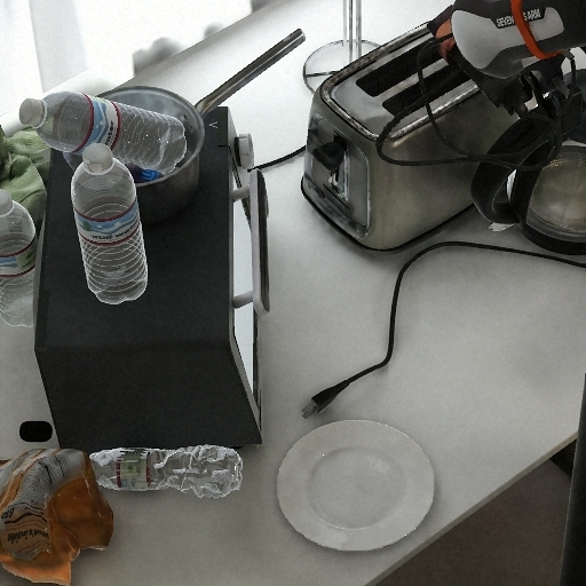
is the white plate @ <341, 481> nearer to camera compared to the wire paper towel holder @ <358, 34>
yes
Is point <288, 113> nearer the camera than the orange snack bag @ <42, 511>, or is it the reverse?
the orange snack bag @ <42, 511>
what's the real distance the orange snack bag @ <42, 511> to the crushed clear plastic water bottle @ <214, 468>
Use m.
~0.19 m
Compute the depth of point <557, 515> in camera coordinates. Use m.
~2.73 m
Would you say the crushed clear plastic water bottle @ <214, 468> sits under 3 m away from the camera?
yes
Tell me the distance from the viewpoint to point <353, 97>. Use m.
~2.03 m
